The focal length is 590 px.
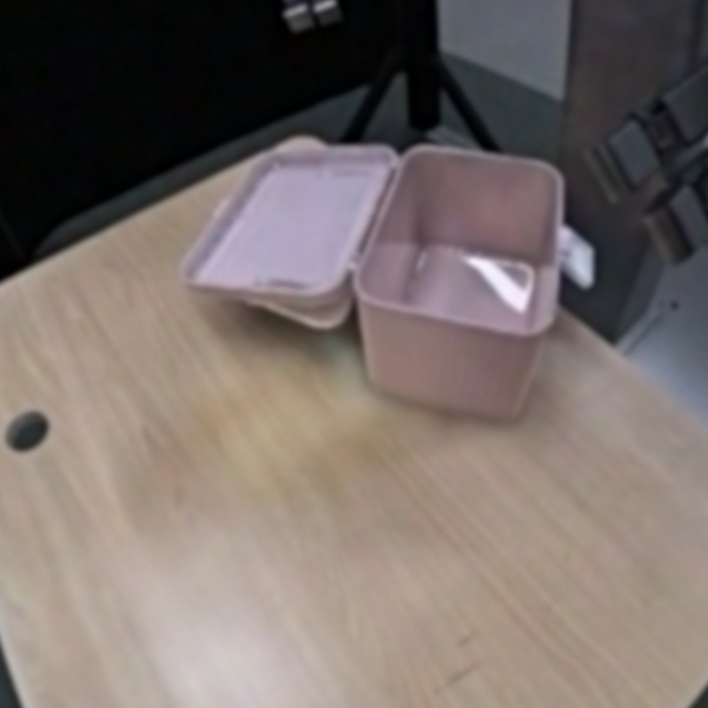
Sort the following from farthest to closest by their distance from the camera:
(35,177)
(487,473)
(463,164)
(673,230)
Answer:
(35,177) > (463,164) > (487,473) > (673,230)

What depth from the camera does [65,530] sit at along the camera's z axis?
451mm

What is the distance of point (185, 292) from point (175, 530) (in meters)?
0.277

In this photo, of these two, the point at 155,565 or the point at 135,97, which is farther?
the point at 135,97

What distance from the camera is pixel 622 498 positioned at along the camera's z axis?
1.523ft

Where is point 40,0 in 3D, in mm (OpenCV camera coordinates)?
(-731, -872, 1121)

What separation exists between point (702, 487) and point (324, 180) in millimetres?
469

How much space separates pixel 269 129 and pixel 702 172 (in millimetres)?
1867

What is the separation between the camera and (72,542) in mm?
445

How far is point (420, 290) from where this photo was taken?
2.001 feet

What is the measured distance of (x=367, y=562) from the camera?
443 millimetres

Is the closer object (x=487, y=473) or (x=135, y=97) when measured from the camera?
(x=487, y=473)

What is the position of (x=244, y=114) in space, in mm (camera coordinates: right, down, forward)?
(-336, -778, 1795)

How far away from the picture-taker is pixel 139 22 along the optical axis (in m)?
1.354

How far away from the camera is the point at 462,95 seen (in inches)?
63.49

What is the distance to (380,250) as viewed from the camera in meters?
0.506

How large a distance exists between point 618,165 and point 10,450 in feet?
1.781
